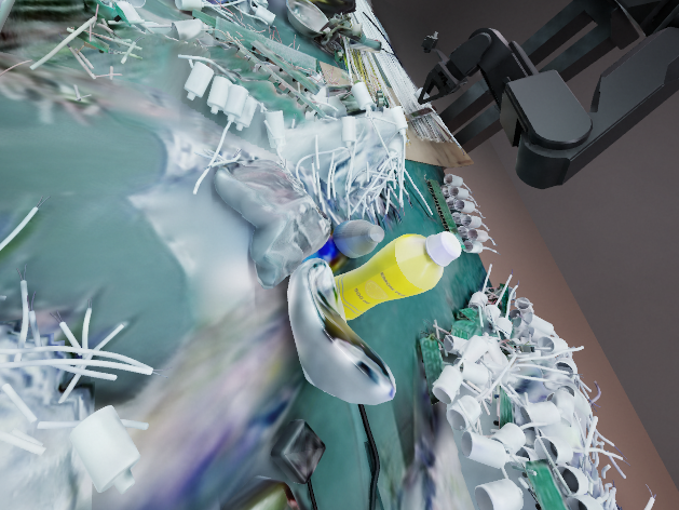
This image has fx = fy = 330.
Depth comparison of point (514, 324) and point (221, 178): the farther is point (514, 324).
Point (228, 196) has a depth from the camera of 41.8 cm.
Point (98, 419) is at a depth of 22.7 cm.
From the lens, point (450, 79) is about 69.1 cm away.
